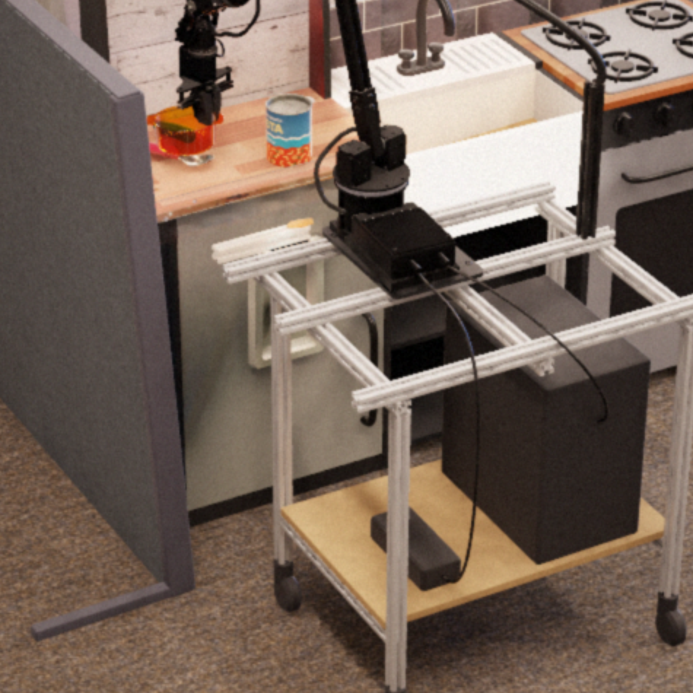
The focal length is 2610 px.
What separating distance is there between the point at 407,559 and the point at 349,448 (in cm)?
62.3

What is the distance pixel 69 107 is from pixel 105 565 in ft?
2.278

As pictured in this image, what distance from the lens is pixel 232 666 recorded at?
11.376 ft

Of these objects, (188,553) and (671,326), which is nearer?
(188,553)

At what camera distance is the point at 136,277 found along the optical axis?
331.3 centimetres

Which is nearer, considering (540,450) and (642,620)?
(540,450)

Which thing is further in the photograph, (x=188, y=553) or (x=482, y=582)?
(x=188, y=553)

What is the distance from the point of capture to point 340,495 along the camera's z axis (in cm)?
350.8

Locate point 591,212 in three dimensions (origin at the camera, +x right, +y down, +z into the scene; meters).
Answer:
(0.316, -0.173, 3.366)

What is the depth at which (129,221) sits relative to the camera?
3267 mm

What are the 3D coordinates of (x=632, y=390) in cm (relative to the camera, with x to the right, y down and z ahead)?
(36.1, 5.5, 330.2)

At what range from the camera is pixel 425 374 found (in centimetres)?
309.5

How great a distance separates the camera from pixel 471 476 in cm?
347.0

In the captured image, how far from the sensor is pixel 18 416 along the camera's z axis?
13.047ft

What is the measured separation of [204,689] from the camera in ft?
11.238

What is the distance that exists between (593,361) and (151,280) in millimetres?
570

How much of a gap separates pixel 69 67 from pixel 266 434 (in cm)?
68.8
